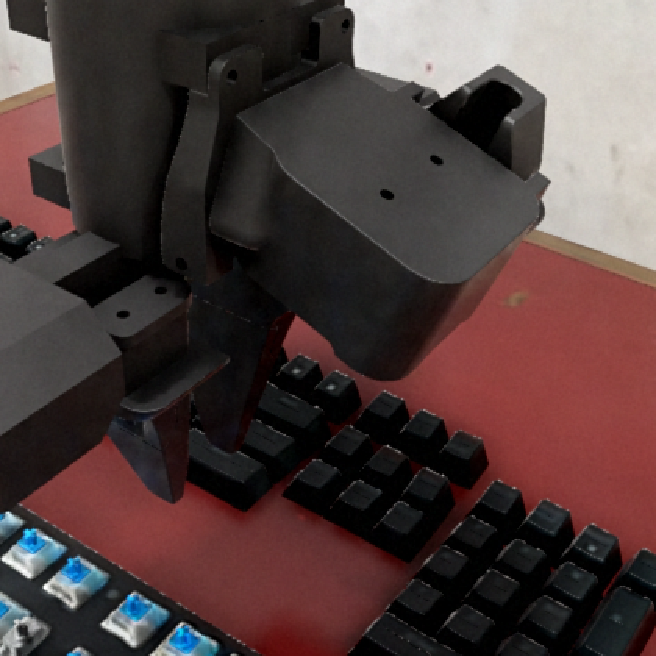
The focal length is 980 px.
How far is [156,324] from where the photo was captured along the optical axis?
0.213 metres

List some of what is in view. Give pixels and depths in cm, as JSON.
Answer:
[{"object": "black keycap", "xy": [361, 519], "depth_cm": 34.9}]

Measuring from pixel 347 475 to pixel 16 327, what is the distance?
0.671 feet

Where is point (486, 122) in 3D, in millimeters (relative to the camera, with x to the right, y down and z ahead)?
(37, -48, 230)

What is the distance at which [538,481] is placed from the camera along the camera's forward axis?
380 millimetres

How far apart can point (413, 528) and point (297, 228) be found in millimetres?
177

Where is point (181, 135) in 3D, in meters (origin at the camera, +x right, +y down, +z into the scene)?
(-0.030, -0.039, 0.198)

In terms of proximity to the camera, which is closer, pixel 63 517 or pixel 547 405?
pixel 63 517

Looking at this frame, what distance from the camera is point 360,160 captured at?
7.89 inches

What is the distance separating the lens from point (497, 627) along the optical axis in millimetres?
317

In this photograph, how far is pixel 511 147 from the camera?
21.5 centimetres

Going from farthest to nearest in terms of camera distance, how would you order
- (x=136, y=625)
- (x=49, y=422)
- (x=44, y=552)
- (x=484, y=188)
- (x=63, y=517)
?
(x=63, y=517)
(x=44, y=552)
(x=136, y=625)
(x=484, y=188)
(x=49, y=422)

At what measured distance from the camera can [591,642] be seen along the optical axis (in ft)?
1.003

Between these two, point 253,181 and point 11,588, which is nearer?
point 253,181

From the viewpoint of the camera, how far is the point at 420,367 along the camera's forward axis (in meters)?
0.436

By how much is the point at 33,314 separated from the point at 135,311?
29mm

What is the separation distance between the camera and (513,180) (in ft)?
0.703

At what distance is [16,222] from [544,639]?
351 millimetres
